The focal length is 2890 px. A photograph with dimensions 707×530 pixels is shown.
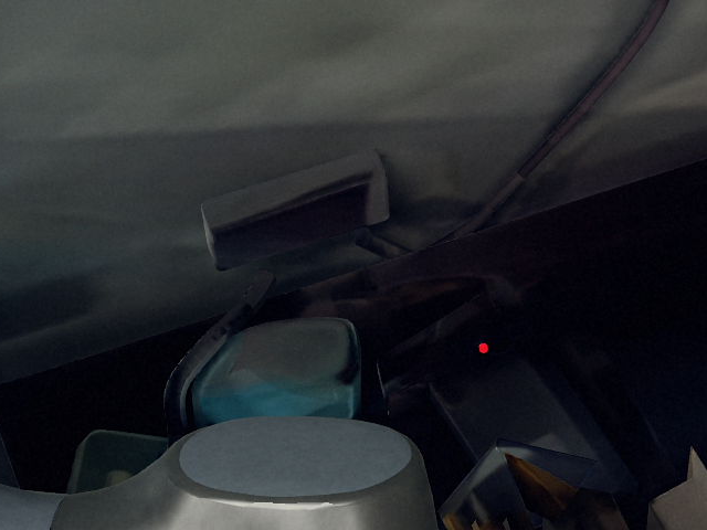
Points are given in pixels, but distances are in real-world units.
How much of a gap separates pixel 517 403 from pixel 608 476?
7.6cm

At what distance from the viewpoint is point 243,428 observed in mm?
1178

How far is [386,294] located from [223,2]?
1.003 feet

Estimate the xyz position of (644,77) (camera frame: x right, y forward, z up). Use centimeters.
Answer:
(19.2, 190.5, 12.3)

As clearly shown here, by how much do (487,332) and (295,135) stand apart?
7.05 inches

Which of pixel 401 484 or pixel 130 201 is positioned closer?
pixel 401 484

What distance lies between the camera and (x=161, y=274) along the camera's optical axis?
1.911 metres

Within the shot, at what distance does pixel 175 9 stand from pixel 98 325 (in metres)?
0.333

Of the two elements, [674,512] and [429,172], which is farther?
[429,172]

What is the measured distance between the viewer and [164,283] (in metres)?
1.921

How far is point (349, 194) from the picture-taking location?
1.856 metres

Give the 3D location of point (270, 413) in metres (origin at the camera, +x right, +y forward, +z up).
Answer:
(-0.053, 1.821, -0.094)

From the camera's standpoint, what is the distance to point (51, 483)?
185.6 centimetres

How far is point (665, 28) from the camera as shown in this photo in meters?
1.863

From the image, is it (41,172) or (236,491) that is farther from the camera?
(41,172)

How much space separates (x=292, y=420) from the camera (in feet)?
3.896

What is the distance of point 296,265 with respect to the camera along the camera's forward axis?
1.959 metres

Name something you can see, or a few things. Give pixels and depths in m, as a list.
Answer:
- open box [495, 500]: 1.695 m
- cable [581, 106]: 1.891 m
